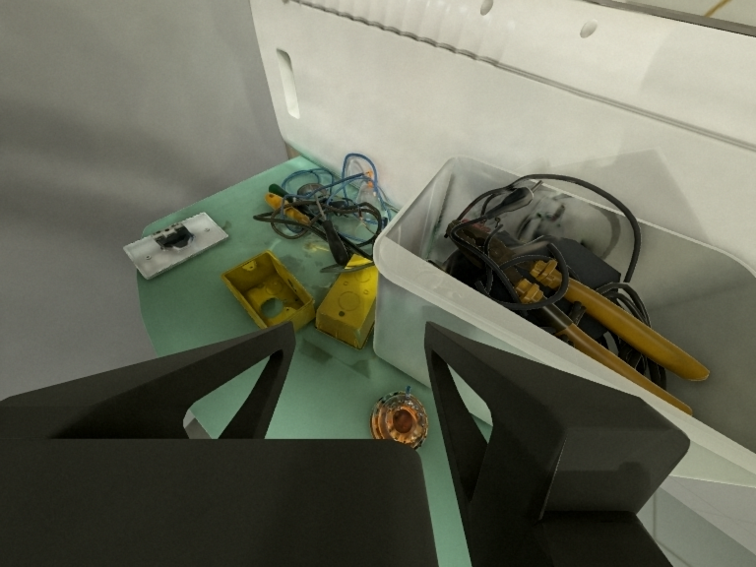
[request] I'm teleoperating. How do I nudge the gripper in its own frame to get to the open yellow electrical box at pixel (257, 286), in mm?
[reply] Left: 163 mm, then down: 59 mm, then forward: 197 mm
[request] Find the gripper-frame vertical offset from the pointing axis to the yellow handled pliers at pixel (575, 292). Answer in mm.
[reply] Down: 13 mm
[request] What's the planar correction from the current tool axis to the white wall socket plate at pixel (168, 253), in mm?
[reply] Left: 303 mm, then down: 19 mm
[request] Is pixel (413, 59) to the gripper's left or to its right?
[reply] Right
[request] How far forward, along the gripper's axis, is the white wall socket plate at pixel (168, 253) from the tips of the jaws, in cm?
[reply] 23.0 cm
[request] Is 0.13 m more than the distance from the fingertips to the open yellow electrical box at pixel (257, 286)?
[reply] No
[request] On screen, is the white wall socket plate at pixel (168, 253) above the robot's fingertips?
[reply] Yes
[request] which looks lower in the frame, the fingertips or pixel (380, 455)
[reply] Pixel (380, 455)
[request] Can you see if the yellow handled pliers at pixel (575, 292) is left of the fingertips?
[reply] No
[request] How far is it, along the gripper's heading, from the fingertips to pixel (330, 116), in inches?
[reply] 13.3 in
